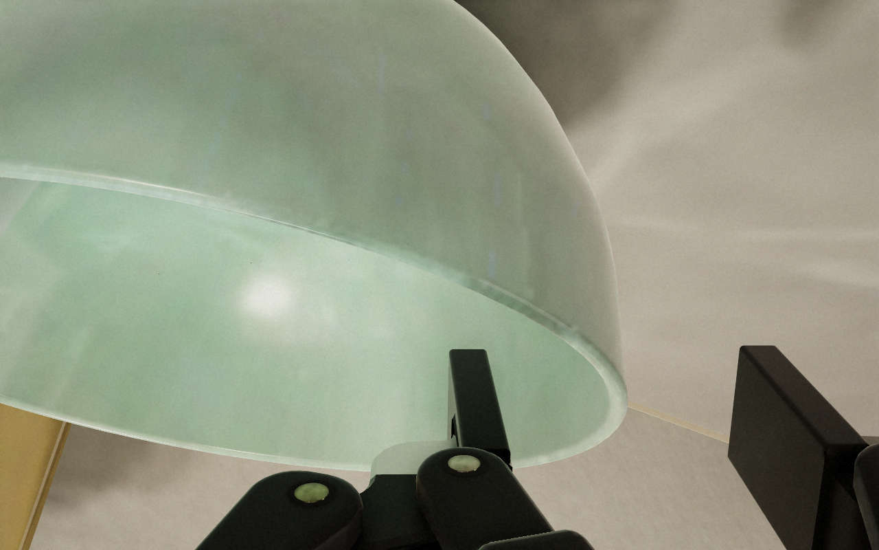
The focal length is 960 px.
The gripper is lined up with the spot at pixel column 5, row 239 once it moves 0.125 m to the left and 0.012 m up.
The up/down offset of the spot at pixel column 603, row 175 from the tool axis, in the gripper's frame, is 0.021 m up.
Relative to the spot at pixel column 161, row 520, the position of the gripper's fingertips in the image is higher.
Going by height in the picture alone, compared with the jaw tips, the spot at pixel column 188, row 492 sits lower.
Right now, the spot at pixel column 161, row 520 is 0.366 m from the gripper tips.
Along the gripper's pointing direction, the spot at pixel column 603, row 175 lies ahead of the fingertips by 0.079 m.
